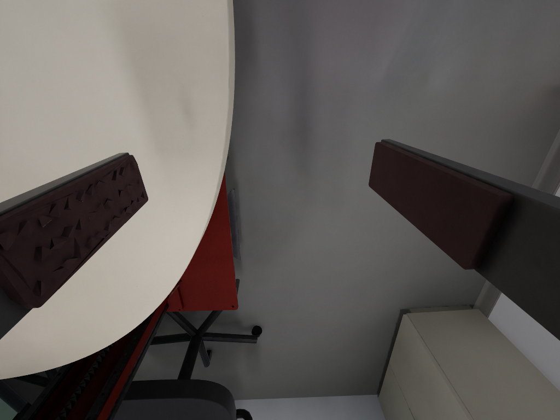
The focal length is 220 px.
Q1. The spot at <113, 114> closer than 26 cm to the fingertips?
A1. Yes.

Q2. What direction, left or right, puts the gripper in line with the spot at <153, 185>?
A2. Left.

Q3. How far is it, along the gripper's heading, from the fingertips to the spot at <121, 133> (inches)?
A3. Around 3.6 in.

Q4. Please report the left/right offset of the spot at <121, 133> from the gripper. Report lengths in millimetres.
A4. Left by 102 mm.

